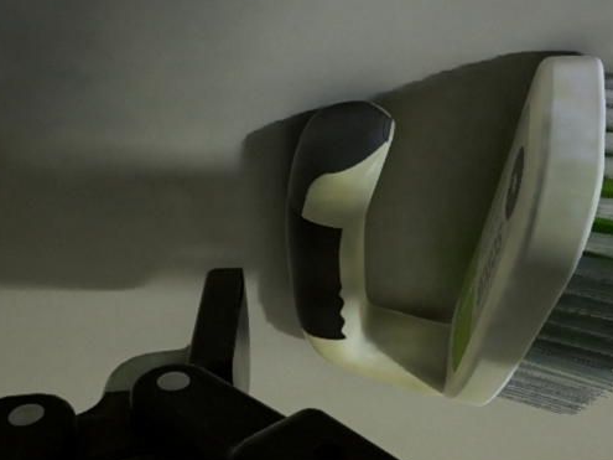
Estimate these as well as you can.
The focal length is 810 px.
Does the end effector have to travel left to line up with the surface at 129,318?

yes

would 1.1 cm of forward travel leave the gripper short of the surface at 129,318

yes

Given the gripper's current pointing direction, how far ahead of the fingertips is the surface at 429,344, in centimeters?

1.9 cm

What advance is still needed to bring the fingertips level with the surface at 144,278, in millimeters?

12 mm

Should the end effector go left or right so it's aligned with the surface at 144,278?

left

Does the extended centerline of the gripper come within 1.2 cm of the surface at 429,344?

no

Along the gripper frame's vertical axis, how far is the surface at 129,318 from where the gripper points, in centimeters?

2.0 cm down

